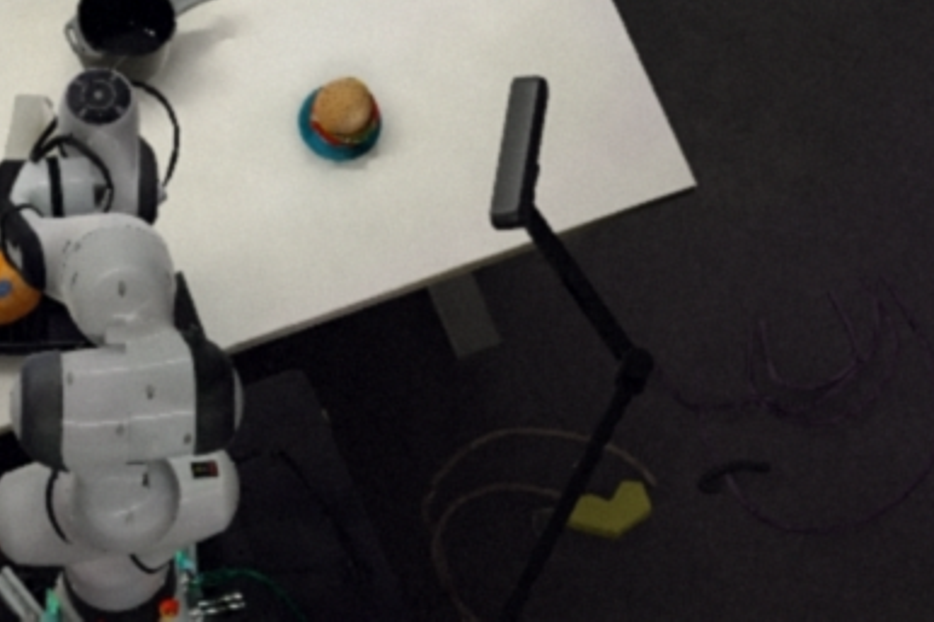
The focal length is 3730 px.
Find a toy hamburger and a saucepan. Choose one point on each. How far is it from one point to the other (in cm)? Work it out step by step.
Toy hamburger: at (349, 100), depth ≈ 434.3 cm
Saucepan: at (117, 15), depth ≈ 444.0 cm
Gap in the image plane ≈ 29.5 cm
Depth gap = 444.0 - 434.3 = 9.7 cm
Straight-line distance = √(gap in the image plane² + depth gap²) = √(29.5² + 9.7²) = 31.1 cm
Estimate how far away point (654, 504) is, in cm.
502.9
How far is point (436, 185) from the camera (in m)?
4.38
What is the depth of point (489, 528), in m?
5.00
